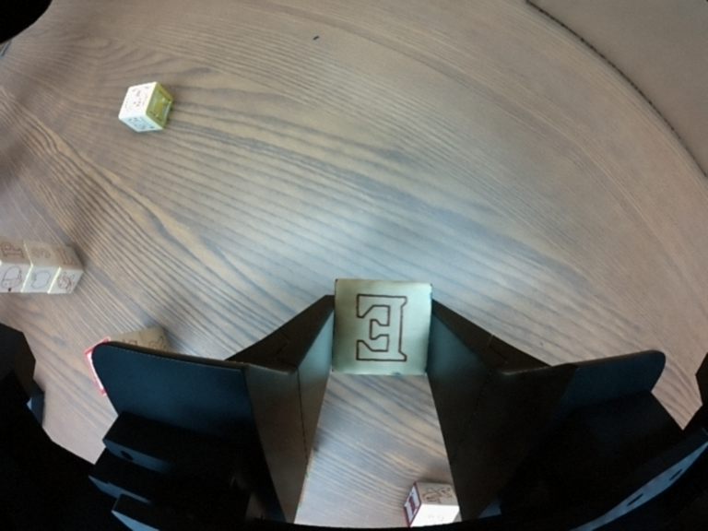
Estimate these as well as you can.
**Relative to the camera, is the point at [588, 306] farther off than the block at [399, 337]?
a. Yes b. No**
a.

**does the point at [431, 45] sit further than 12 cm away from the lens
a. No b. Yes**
b.

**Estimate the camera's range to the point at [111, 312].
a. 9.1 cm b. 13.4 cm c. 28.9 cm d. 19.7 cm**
d.

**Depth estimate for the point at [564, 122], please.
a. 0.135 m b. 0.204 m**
b.

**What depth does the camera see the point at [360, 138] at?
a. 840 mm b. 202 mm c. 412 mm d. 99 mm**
b.

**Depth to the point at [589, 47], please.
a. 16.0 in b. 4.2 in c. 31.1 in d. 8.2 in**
d.

